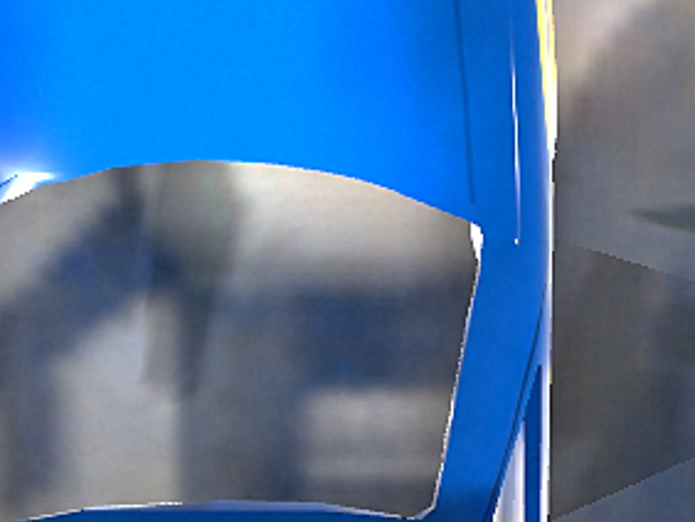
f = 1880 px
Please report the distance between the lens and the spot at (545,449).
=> 5 inches
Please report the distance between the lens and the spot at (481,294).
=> 5 inches
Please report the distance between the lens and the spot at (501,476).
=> 5 inches
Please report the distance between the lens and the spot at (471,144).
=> 5 inches
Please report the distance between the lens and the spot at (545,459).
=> 5 inches
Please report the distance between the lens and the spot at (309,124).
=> 5 inches
